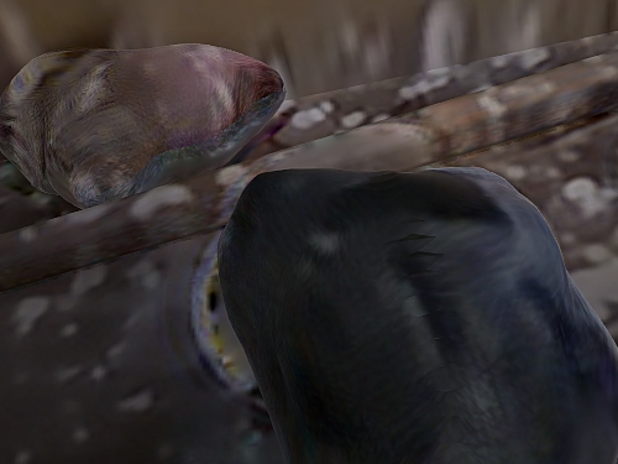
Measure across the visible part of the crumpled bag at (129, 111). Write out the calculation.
Real size ≈ 19.9 cm
Edge pixels: (0, 150), (272, 68)
Size in pixels = √((272 − 0)² + (150 − 68)²) = 284 px
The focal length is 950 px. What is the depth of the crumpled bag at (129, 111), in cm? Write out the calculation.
Distance = focal length × real size ÷ size in pixels = 950 × 19.9 ÷ 284 = 66.6 cm
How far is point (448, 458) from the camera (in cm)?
27.5
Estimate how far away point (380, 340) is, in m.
0.28
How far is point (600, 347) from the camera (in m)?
0.30
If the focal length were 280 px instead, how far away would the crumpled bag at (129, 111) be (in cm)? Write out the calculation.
Distance = focal length × real size ÷ size in pixels = 280 × 19.9 ÷ 284 = 19.6 cm
